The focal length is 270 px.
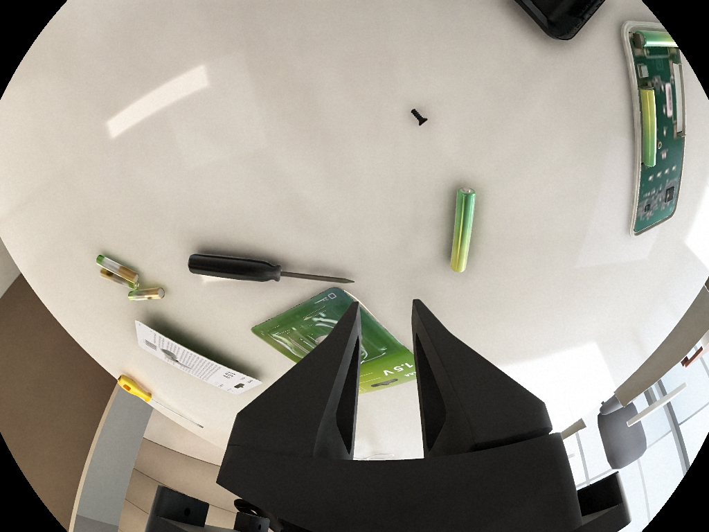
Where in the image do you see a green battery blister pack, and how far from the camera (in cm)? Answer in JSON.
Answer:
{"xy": [370, 371], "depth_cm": 19.7}

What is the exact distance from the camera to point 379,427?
0.986 ft

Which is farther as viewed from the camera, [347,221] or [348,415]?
[347,221]

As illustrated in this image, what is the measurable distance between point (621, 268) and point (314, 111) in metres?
0.213

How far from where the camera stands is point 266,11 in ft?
0.201

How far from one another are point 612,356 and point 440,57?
0.355 metres

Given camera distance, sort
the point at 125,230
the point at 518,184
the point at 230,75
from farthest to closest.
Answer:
1. the point at 125,230
2. the point at 518,184
3. the point at 230,75

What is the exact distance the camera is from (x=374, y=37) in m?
0.069

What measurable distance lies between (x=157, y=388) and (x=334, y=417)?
0.422m

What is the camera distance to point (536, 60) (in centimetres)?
6.4

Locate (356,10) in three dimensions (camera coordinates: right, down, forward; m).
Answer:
(0.001, -0.086, 0.062)

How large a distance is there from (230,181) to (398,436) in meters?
0.379

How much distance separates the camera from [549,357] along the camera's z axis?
0.623ft

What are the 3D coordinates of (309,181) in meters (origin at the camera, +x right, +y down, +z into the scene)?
(-0.019, -0.035, 0.106)

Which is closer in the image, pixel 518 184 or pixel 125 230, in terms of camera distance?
pixel 518 184

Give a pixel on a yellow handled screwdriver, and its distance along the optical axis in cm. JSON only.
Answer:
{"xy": [139, 392], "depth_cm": 31.0}

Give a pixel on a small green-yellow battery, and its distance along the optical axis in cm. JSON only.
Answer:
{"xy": [460, 229], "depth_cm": 10.8}

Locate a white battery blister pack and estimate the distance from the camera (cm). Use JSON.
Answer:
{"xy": [165, 349], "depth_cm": 19.1}

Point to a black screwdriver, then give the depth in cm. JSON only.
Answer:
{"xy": [208, 262], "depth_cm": 12.6}

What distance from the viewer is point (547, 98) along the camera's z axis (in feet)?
0.240

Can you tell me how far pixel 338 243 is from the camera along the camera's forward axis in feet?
0.410

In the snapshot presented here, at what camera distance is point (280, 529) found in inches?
17.78
